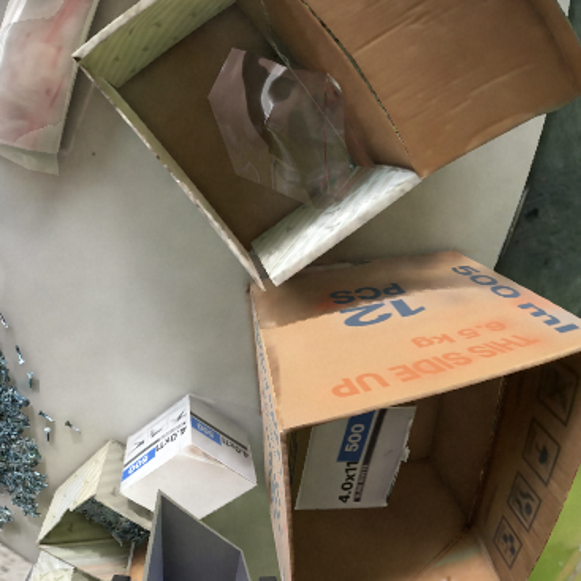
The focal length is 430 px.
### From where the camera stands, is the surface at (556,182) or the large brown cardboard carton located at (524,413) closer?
large brown cardboard carton located at (524,413)

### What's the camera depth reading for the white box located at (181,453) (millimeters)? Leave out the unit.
339

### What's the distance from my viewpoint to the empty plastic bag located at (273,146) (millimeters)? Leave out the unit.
304

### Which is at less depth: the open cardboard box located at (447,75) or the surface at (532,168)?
open cardboard box located at (447,75)

